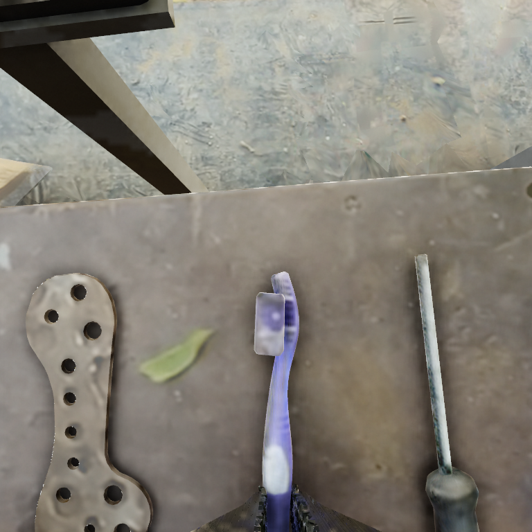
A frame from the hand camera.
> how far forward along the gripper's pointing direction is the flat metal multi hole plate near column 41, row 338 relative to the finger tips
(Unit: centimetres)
1.9 centimetres
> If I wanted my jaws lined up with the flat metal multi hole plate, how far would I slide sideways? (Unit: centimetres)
left by 11.2 centimetres
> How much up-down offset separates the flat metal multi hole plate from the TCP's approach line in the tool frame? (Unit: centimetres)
up by 6.8 centimetres
